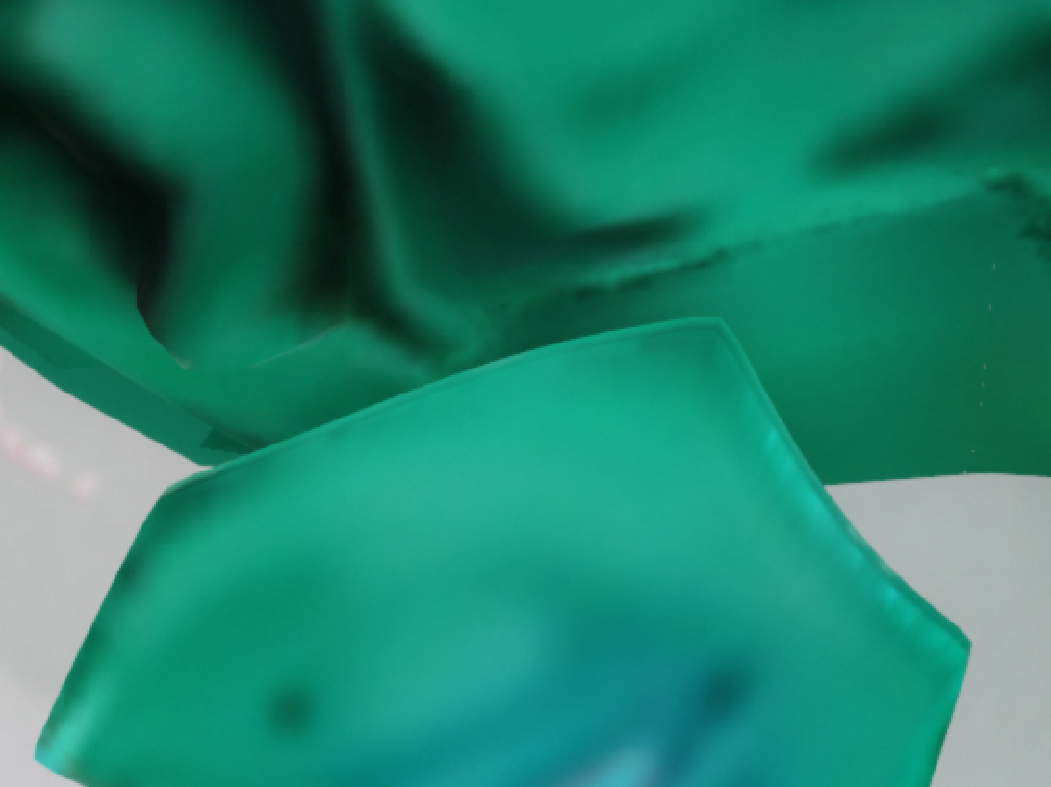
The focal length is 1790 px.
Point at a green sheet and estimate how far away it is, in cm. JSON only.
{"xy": [595, 716], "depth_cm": 12.4}
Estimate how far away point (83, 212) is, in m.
0.145
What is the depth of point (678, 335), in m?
0.126
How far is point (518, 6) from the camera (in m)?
0.128
